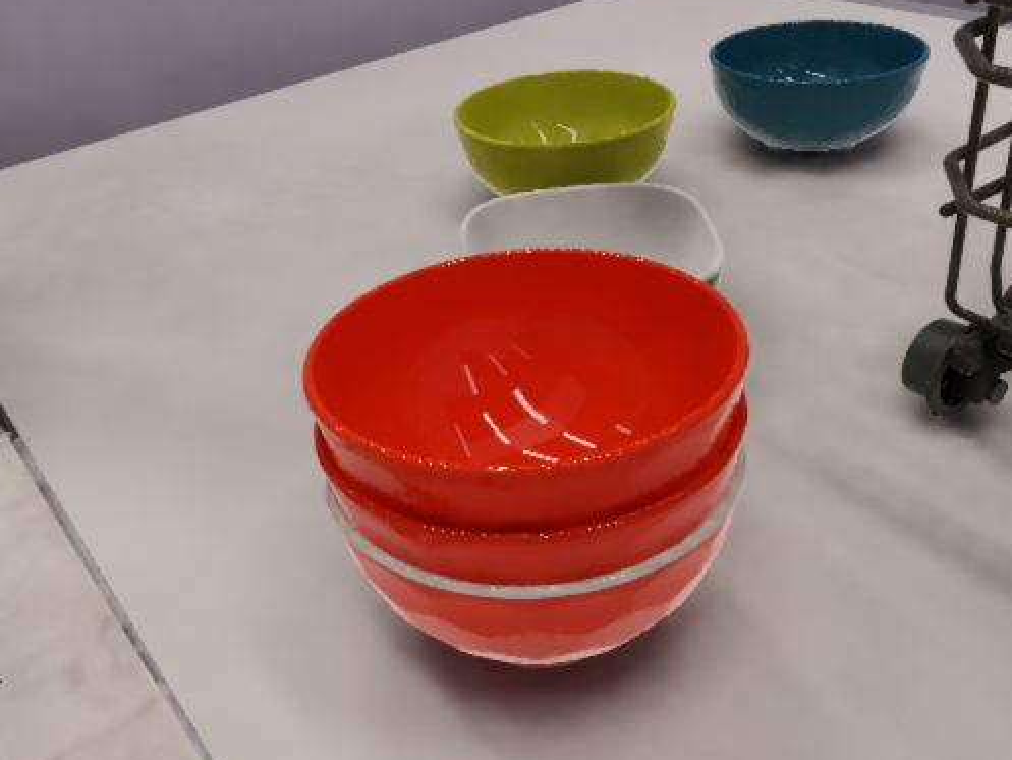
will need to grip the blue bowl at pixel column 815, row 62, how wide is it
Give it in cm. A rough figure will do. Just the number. 10
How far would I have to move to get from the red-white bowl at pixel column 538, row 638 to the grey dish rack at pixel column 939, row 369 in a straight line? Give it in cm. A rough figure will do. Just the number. 19
